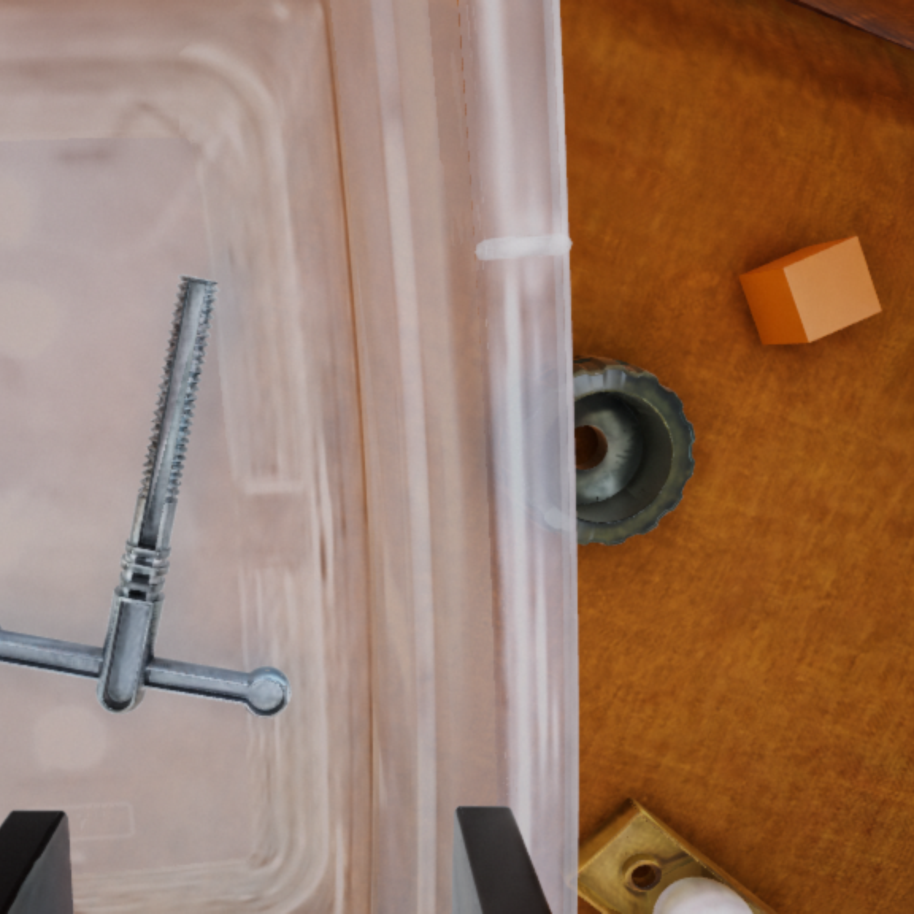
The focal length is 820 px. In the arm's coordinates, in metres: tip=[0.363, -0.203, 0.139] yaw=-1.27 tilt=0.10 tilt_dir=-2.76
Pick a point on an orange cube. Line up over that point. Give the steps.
Orange cube: pixel (830, 283)
Where the gripper would land: (307, 500)
Gap right in the picture ≈ 0.164 m
Gap up in the picture ≈ 0.072 m
Picture right, in the arm's axes = (cos(yaw), sin(yaw)) = (cos(-1.27), sin(-1.27)) = (0.296, -0.955)
Picture up, in the arm's axes = (-sin(yaw), cos(yaw)) = (0.955, 0.296)
Move = gap right · picture right + gap up · picture up = 0.164 · (0.296, -0.955) + 0.072 · (0.955, 0.296) = (0.117, -0.135) m
New position = tip + move = (0.363, -0.203) + (0.117, -0.135) = (0.480, -0.338) m
Distance to move = √(0.117² + (-0.135)²) = 0.179 m
Lined up already (within 0.02 m)? 0.179 ≥ 0.02, so no
